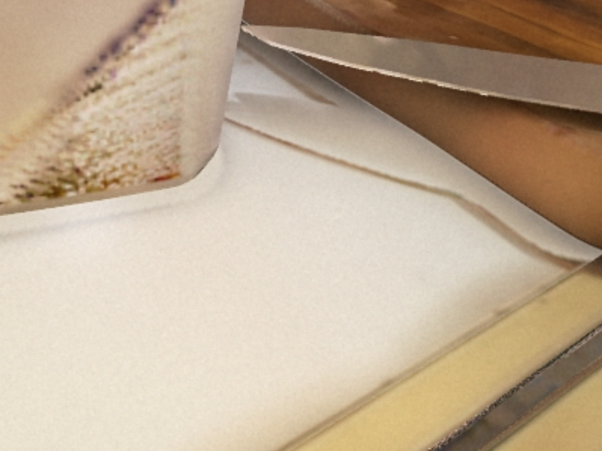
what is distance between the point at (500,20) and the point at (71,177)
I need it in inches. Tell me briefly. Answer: Roughly 7.8 inches.
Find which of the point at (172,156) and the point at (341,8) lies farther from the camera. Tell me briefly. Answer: Probably the point at (341,8).
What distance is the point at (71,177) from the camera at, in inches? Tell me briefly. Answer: Somewhere near 4.9 inches.
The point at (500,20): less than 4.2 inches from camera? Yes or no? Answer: No.
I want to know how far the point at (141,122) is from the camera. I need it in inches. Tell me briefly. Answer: The point at (141,122) sits about 4.8 inches away.
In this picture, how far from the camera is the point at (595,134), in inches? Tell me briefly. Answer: Depth: 6.3 inches.
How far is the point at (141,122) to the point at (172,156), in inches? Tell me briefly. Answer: 0.7 inches or so.
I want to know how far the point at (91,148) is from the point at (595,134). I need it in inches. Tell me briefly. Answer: About 6.1 inches apart.
